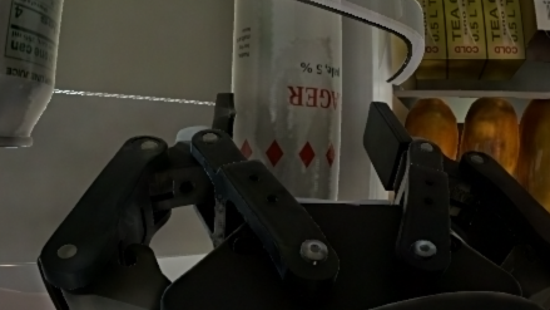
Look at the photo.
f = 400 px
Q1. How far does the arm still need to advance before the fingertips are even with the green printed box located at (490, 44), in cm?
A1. 26.5 cm ahead.

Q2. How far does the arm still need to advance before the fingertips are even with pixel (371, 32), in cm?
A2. 3.4 cm ahead.

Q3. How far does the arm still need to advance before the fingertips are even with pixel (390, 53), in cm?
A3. 3.2 cm ahead.

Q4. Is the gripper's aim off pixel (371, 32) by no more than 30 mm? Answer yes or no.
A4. No

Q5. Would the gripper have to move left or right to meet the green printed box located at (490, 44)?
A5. The green printed box located at (490, 44)? right.

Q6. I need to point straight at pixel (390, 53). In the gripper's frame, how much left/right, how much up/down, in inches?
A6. It's 2.0 in right and 0.8 in up in the gripper's frame.

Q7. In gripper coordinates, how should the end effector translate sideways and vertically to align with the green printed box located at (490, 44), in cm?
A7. Go 28.8 cm right and 2.1 cm down.

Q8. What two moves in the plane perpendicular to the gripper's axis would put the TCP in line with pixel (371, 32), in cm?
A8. It's 4.0 cm right and 3.1 cm up.

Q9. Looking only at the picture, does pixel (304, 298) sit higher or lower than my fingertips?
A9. Pixel (304, 298) is lower in the picture.

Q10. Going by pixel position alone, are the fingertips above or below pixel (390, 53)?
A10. The fingertips appear below pixel (390, 53) in the image.

